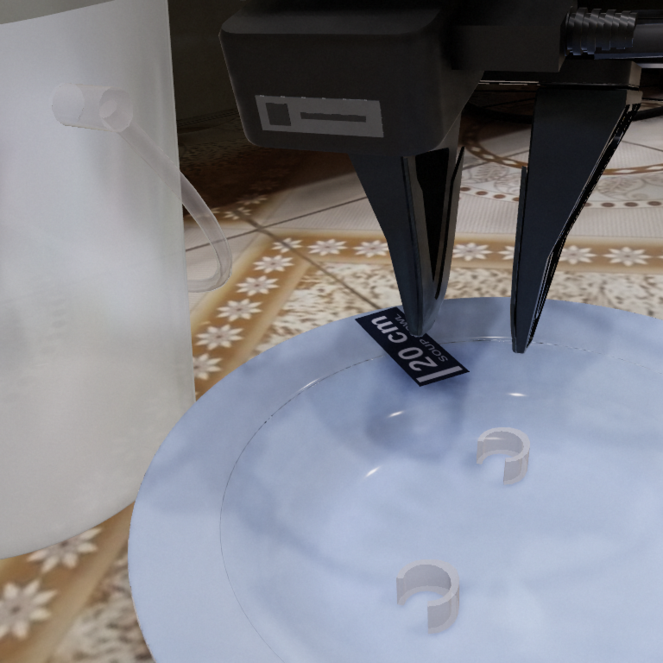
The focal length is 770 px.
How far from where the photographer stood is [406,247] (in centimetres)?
22.3

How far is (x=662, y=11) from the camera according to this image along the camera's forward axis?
0.17 metres

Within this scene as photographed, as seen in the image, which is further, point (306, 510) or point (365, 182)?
point (306, 510)

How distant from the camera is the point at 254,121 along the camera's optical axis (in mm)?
149

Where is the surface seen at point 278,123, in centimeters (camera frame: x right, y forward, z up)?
(-1.0, 14.7, 4.0)

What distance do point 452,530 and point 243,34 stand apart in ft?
0.52

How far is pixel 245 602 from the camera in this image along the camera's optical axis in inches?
7.34

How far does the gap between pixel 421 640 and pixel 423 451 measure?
7.5 centimetres

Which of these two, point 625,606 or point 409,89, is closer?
point 409,89

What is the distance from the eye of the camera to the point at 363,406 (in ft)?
0.88

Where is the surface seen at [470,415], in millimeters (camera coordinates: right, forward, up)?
(49, 272, -30)

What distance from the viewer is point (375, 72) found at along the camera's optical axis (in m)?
0.13

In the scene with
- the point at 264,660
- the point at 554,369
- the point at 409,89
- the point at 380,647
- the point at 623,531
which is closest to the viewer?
the point at 409,89

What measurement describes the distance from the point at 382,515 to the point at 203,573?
7.0cm

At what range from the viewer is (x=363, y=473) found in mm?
255

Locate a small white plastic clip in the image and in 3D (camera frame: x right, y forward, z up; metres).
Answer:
(520,447), at (0.062, 0.253, -0.038)

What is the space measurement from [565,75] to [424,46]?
0.06 meters

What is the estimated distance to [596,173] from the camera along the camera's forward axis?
0.23m
